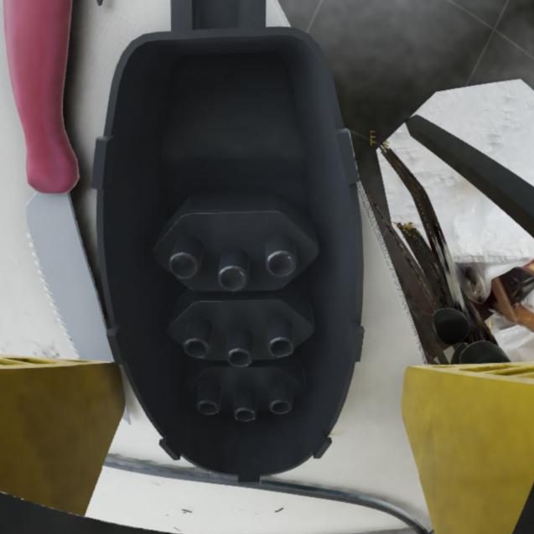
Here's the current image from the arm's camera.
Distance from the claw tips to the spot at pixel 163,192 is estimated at 2.3 inches.
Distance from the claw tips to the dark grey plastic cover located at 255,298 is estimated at 1.0 inches.
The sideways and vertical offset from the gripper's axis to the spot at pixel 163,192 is 1.0 inches left and 2.0 inches up.
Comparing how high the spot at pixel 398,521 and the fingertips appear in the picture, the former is lower.
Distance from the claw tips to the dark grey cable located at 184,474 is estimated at 4.1 inches.
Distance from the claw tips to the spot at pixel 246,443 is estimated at 1.5 inches.
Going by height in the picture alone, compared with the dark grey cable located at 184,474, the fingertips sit higher.
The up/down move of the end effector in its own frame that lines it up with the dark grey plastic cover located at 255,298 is 0.9 inches up.
